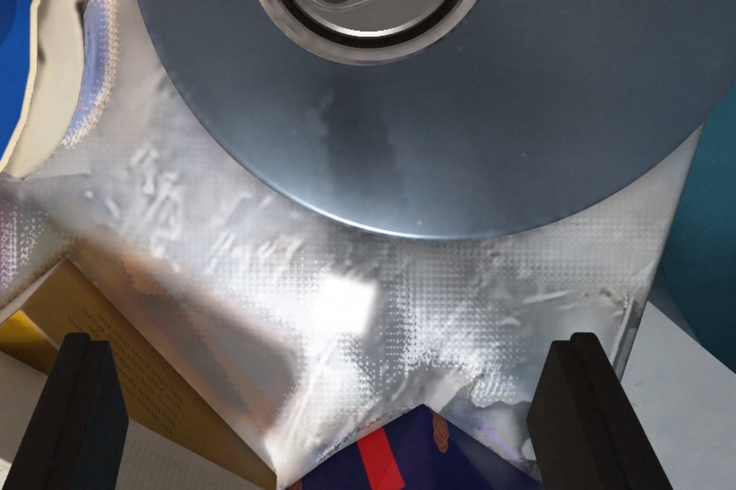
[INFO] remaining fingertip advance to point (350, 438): 11.9 centimeters.
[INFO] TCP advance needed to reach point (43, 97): 17.7 centimeters.
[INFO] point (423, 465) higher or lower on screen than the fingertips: Lower.
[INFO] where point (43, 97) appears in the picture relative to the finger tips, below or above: Above.
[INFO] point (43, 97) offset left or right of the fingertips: 10.6 centimeters left.
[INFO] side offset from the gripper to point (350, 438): 1.9 centimeters right.
